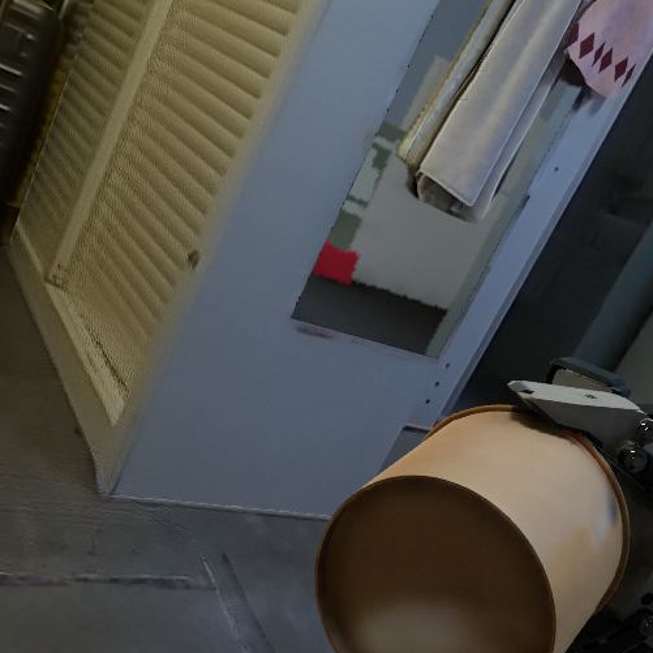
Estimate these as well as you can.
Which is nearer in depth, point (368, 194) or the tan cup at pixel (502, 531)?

tan cup at pixel (502, 531)

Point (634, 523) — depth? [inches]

12.2

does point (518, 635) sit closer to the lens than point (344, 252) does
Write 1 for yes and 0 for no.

1

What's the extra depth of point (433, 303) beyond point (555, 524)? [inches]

55.6

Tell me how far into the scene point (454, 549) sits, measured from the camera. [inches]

8.9

